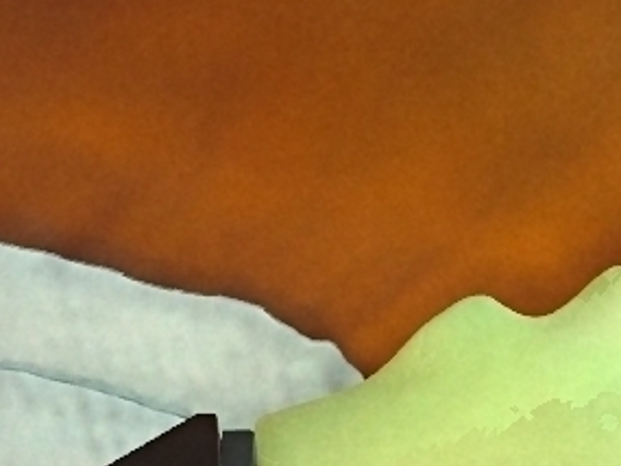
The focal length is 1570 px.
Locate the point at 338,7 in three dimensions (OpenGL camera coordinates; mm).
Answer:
(3, 21, -147)

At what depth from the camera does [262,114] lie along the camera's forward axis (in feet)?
0.502

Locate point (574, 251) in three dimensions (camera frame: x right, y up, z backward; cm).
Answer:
(2.7, -0.2, -15.8)

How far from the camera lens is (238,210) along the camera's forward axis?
0.158 metres

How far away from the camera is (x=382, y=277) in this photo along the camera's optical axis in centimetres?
16.1

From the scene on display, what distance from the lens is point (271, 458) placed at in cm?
11.9

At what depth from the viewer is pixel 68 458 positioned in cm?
16.9

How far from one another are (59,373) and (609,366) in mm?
68

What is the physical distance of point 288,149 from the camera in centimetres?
15.5

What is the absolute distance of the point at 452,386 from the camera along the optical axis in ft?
0.391

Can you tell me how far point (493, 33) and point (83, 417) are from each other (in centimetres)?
5.9

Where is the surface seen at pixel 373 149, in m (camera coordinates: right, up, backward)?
(0.006, 0.008, -0.154)

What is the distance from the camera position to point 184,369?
6.48 inches

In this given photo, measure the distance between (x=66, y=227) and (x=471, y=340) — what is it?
54 millimetres

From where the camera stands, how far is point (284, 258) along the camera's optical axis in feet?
0.527
